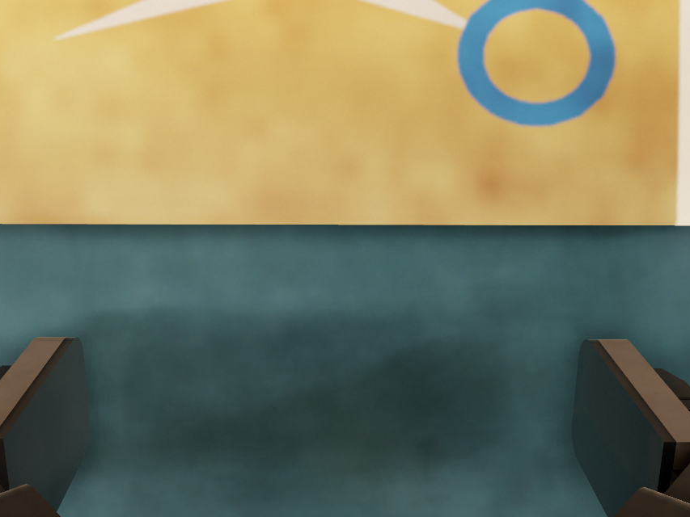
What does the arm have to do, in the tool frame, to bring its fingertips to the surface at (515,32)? The TCP reaches the surface at (515,32) after a tool-frame translation of 3.1 cm right, 5.9 cm up and 0.7 cm forward.
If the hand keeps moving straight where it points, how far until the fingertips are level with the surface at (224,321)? The surface at (224,321) is 1.1 cm ahead.
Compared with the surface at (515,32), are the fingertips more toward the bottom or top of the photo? The fingertips are nearer the bottom of the photo than the surface at (515,32).
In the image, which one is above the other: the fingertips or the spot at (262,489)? In the image, the fingertips are above the spot at (262,489).
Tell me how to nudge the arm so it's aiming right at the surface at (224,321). 2.0 cm left and 0.6 cm up, then it's aligned.
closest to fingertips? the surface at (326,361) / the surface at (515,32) The surface at (326,361) is nearest.
